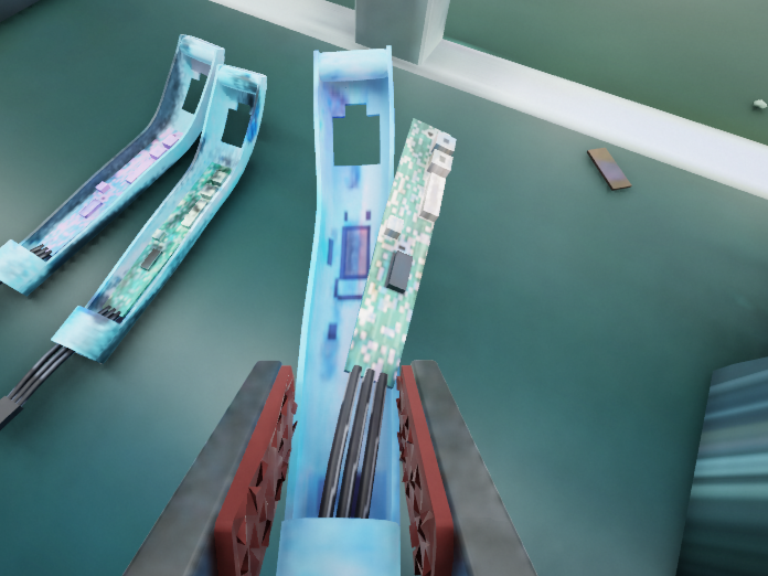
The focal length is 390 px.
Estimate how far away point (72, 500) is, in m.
0.148
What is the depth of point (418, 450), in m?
0.056
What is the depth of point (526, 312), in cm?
18.5
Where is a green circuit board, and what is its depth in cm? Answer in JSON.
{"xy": [404, 202], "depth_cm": 11.3}
